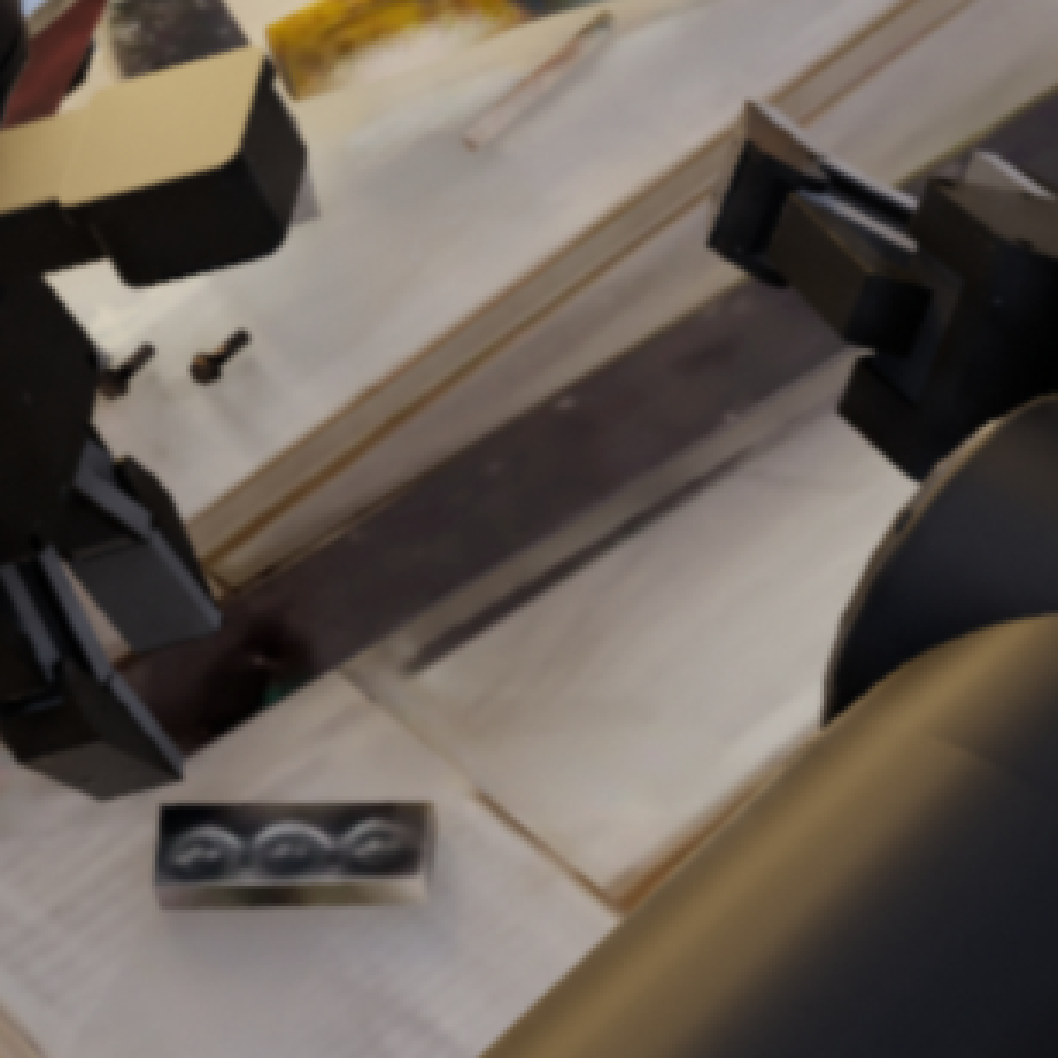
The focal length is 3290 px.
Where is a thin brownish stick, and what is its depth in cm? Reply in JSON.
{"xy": [532, 84], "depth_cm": 112.0}
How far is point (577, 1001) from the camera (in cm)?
45.9
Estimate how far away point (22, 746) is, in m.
0.84
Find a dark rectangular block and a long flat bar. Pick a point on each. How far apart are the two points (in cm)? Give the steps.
Dark rectangular block: pixel (280, 846), depth ≈ 91.7 cm
Long flat bar: pixel (639, 422), depth ≈ 101.1 cm
Gap in the image plane ≈ 16.5 cm
Depth gap = 101.1 - 91.7 = 9.4 cm
Straight-line distance = √(gap in the image plane² + depth gap²) = √(16.5² + 9.4²) = 19.0 cm
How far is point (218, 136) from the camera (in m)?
0.74
